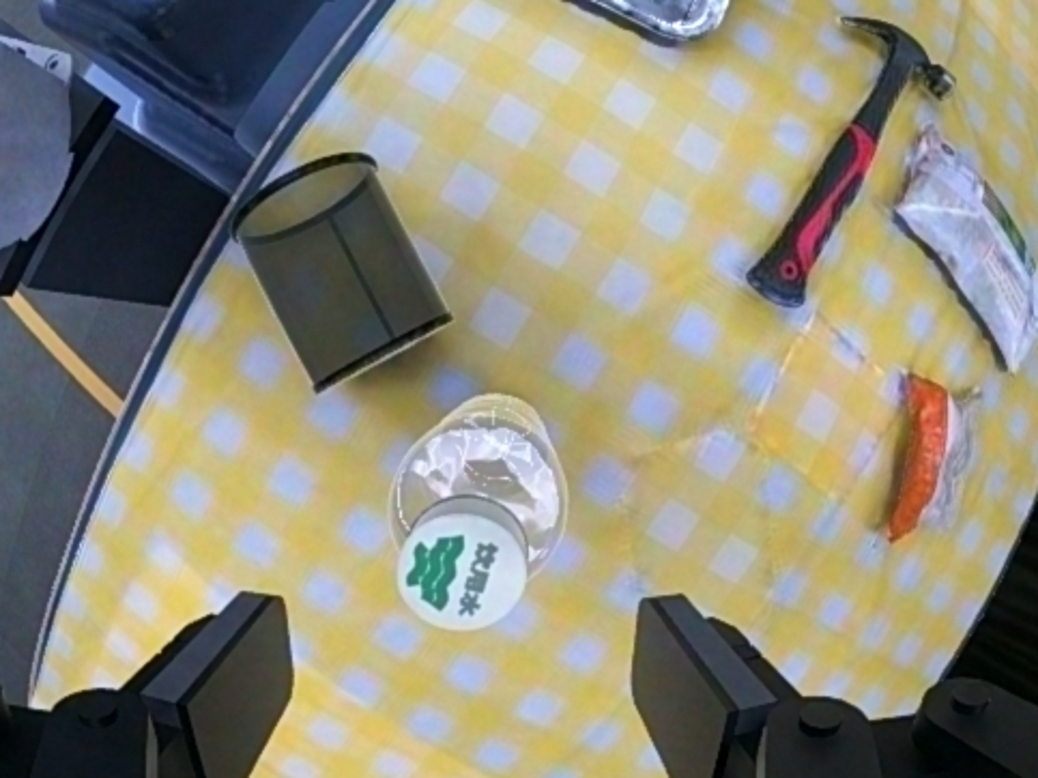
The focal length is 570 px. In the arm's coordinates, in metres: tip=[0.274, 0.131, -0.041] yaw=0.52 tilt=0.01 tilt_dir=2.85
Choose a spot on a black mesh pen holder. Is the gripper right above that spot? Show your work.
Black mesh pen holder: at (347, 258)
Where the gripper would land: (464, 577)
Error right in the image ≈ -0.056 m
Error up in the image ≈ 0.091 m
Image right, in the arm's axes = (cos(yaw), sin(yaw)) = (cos(0.52), sin(0.52)) = (0.868, 0.497)
Image up, in the arm's axes = (-sin(yaw), cos(yaw)) = (-0.497, 0.868)
Move = error right * image right + error up * image up = -0.056 * (0.868, 0.497) + 0.091 * (-0.497, 0.868) = (-0.094, 0.051) m
Goal = tip + move = (0.274, 0.131) + (-0.094, 0.051) = (0.180, 0.182) m
Distance to move = sqrt((-0.094)^2 + 0.051^2) = 0.107 m
Lined up (within 0.02 m)? 0.107 >= 0.02, so no
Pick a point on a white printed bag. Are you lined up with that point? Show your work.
White printed bag: at (972, 241)
Where the gripper would land: (464, 577)
Error right in the image ≈ 0.372 m
Error up in the image ≈ 0.124 m
Image right, in the arm's axes = (cos(yaw), sin(yaw)) = (cos(0.52), sin(0.52)) = (0.868, 0.497)
Image up, in the arm's axes = (-sin(yaw), cos(yaw)) = (-0.497, 0.868)
Move = error right * image right + error up * image up = 0.372 * (0.868, 0.497) + 0.124 * (-0.497, 0.868) = (0.261, 0.293) m
Goal = tip + move = (0.274, 0.131) + (0.261, 0.293) = (0.535, 0.424) m
Distance to move = sqrt(0.261^2 + 0.293^2) = 0.392 m
Lined up (within 0.02 m)? 0.392 >= 0.02, so no
